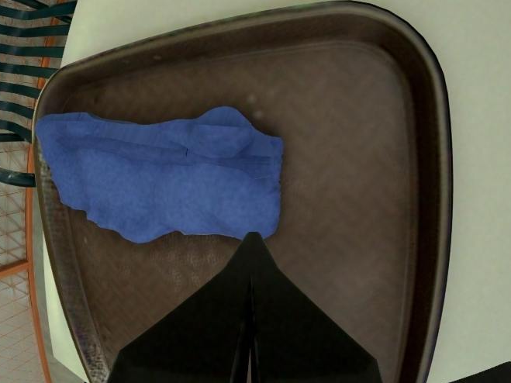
> Operator check: the blue cloth near x=211, y=178 left or right of TCP?
(A) left
(B) right
(A)
> Where does the surface at x=36, y=108 sit relative to the end effector, in its frame, along all three axes?
(A) 19.6 centimetres left, 1.8 centimetres up, 12.9 centimetres forward
(B) 19.6 centimetres right, 1.8 centimetres up, 12.9 centimetres forward
(A)
> As the gripper's camera sees it, which way, up or down, to aim at the surface at x=143, y=324?
(A) up
(B) down
(B)
> The surface at x=143, y=324 on the left side of the tool?
(A) Yes
(B) No
(A)
> Estimate how far from the lens the surface at x=143, y=324 is.
(A) 15.2 centimetres
(B) 23.1 centimetres
(B)
> Q: lateral offset of the surface at x=401, y=185 from the end effector's fingertips.
(A) 8.6 centimetres left
(B) 8.6 centimetres right
(B)
> How much further along its pointing direction must the tool tip go to reach the level of the blue cloth near x=211, y=178?
(A) 11.1 centimetres
(B) 19.9 centimetres
(C) 6.1 centimetres
(D) 3.4 centimetres
(C)
> Along the approach axis only, how far from the fingertips to the surface at x=401, y=185?
(A) 25.5 centimetres
(B) 12.1 centimetres
(C) 53.5 centimetres
(D) 5.8 centimetres
(D)
